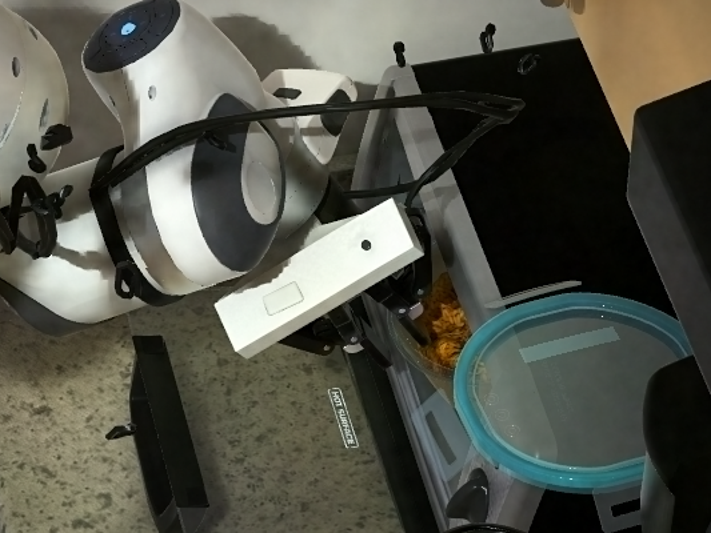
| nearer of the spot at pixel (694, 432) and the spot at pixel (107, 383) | spot at pixel (694, 432) |
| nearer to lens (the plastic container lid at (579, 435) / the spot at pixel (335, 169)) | plastic container lid at (579, 435) |
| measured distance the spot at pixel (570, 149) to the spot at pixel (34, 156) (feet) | 2 |
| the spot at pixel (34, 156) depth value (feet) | 5 |
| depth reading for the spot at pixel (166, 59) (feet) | 6 |
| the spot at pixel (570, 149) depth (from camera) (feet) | 7 |
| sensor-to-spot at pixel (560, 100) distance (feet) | 7 |
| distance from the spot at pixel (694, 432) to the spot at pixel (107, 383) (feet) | 2 |
